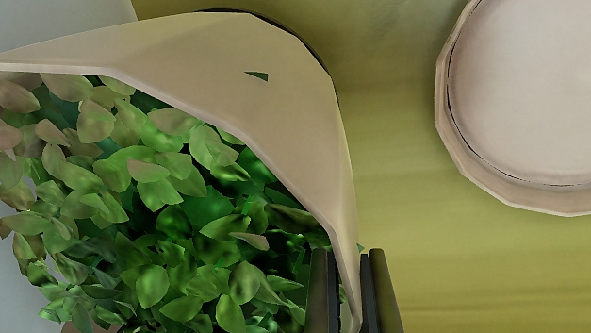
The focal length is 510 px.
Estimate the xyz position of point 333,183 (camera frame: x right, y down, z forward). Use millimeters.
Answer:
(10, 4, 135)

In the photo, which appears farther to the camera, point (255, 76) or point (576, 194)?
point (576, 194)

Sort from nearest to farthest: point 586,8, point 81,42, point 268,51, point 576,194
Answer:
point 81,42, point 268,51, point 586,8, point 576,194

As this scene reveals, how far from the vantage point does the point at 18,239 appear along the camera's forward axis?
172 millimetres

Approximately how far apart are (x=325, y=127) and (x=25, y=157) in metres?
0.093

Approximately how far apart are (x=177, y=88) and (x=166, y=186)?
0.119 feet

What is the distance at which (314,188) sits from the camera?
0.402 ft

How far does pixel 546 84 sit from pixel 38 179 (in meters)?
0.222

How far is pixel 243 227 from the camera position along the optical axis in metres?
0.142

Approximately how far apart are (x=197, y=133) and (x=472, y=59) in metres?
0.160

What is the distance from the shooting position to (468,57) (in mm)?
243

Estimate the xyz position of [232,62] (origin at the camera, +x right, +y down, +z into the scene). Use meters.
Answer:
(-0.018, -0.029, 0.143)

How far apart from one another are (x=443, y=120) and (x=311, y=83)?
0.323 ft

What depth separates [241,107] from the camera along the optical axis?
0.392 ft

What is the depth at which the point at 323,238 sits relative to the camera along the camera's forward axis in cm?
15.2

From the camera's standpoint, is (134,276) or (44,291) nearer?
(134,276)

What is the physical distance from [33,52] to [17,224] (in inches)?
2.56

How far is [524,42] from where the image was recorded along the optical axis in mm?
235

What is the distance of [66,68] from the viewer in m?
0.111

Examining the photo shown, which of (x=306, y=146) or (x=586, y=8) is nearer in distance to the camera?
(x=306, y=146)

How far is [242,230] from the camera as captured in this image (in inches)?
5.60

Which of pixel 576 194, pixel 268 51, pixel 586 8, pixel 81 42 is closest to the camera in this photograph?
pixel 81 42

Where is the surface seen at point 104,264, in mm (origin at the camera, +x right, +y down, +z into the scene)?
(-64, 33, 175)
